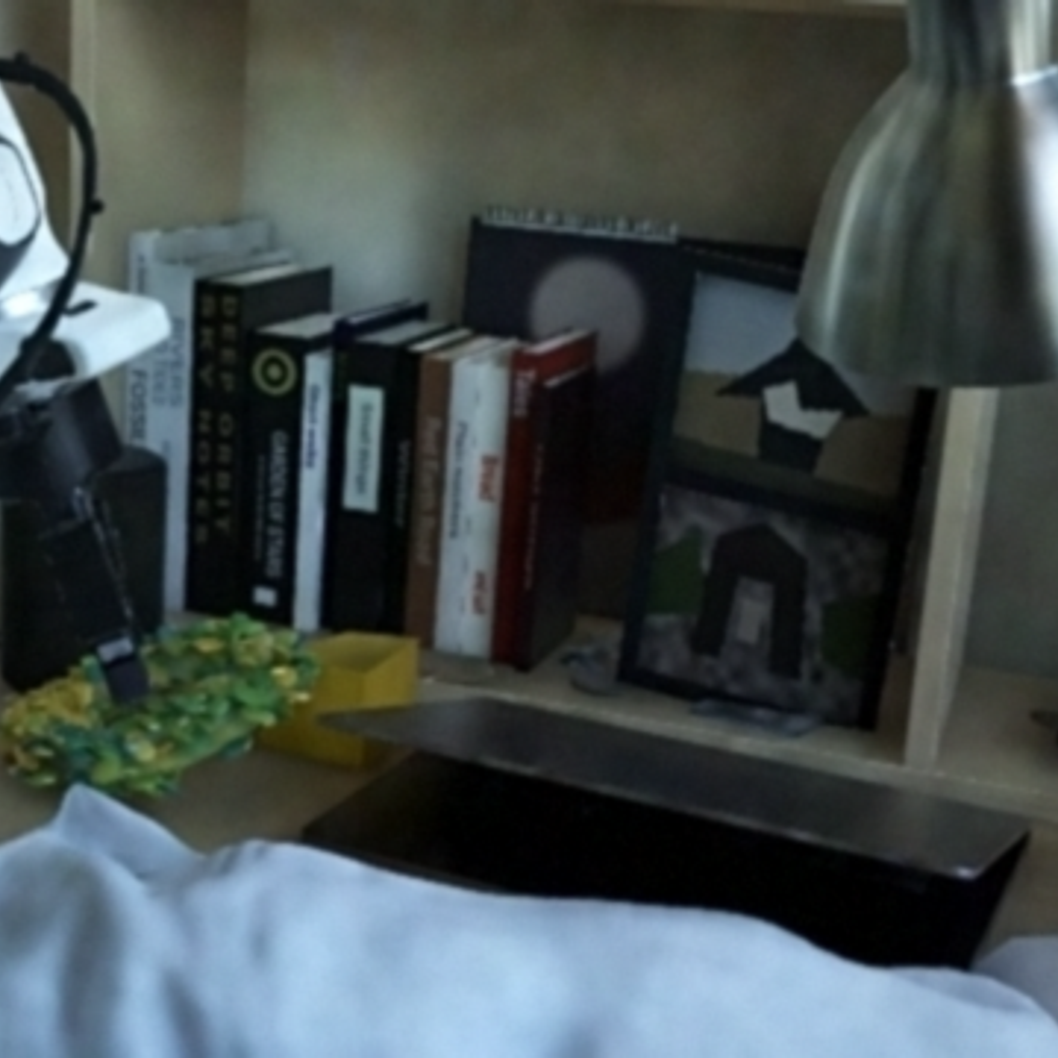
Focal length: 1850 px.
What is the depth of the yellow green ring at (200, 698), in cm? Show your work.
Physical span ≈ 18.3 cm
Edges: (15, 777), (310, 652)
Span in pixels = √((310 - 15)² + (777 - 652)²) = 320 px
Depth = focal length × physical span / span in pixels = 1850 × 18.3 / 320 = 105.8 cm
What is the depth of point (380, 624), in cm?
131.0
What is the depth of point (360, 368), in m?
1.263
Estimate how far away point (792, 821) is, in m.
0.905
